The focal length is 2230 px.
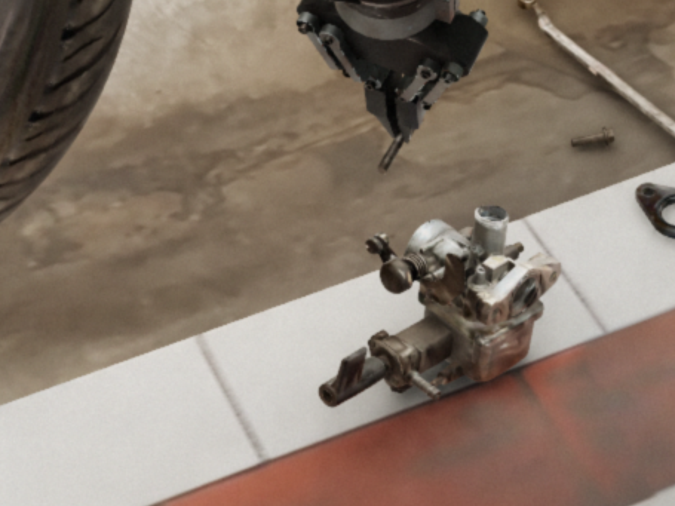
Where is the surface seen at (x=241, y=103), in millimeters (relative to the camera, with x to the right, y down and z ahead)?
(-63, -97, 1444)

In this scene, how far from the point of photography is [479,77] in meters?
1.452

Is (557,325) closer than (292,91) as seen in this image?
Yes

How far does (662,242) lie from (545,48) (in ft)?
0.747

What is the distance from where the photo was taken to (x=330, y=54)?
1.107 m

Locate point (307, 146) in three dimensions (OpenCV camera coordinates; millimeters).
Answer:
(-19, -68, 1414)

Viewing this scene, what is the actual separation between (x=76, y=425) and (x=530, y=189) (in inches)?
13.23

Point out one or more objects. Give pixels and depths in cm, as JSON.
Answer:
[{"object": "dark diamond-shaped flange", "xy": [657, 190], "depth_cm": 131.0}, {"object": "grey metal carburetor", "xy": [497, 299], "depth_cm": 116.7}]

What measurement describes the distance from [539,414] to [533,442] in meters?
0.019

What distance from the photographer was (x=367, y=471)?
1184 mm

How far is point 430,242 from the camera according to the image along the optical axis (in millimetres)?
1207

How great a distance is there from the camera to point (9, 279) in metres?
1.343

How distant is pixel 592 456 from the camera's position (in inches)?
46.72

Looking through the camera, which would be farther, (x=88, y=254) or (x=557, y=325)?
(x=88, y=254)

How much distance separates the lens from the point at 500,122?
1422 millimetres

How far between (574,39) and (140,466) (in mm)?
463

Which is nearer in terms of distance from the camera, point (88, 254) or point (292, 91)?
point (88, 254)

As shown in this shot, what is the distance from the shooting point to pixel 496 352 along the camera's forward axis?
3.935ft
